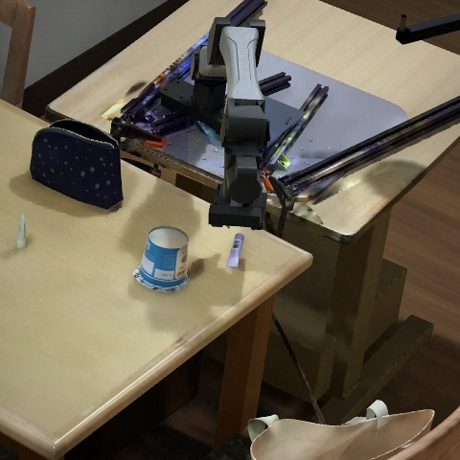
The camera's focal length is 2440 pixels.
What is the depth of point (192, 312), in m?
4.28
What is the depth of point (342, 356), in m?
5.20
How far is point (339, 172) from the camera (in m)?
4.73
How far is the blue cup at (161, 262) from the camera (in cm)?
435.4
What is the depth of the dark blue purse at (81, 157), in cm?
449.5
